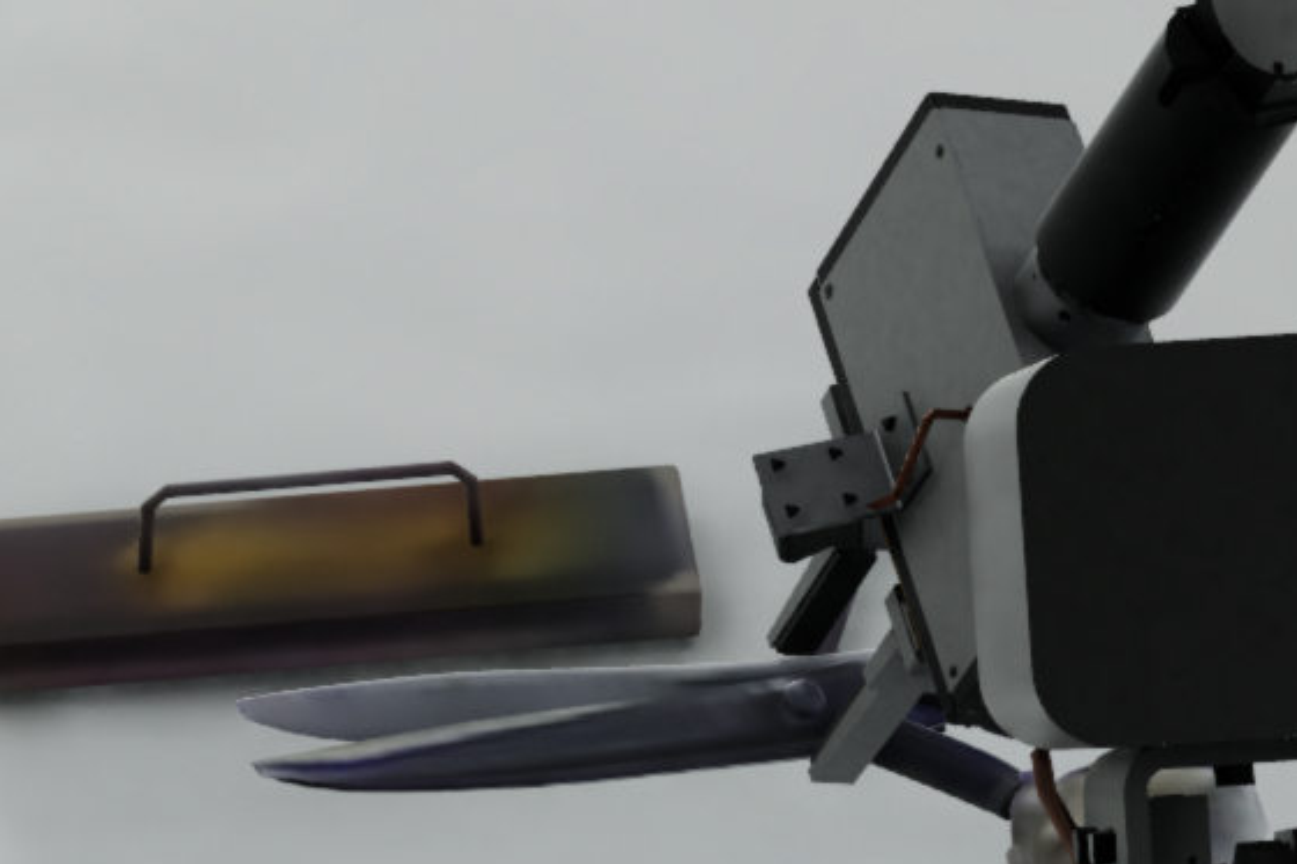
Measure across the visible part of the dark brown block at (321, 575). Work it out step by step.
Actual span ≈ 6.1 cm
Edges: (313, 472), (329, 666)
Span in the image = sqrt((329 - 313)^2 + (666 - 472)^2) = 195 px
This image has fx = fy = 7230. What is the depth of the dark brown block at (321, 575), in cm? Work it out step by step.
Depth = focal length * actual span / span in the image = 7230 * 6.1 / 195 = 226.2 cm
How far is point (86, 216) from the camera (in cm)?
235.9
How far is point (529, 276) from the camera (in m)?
2.332
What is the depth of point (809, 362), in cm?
230.0
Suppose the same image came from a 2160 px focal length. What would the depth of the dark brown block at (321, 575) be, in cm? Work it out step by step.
Depth = focal length * actual span / span in the image = 2160 * 6.1 / 195 = 67.6 cm
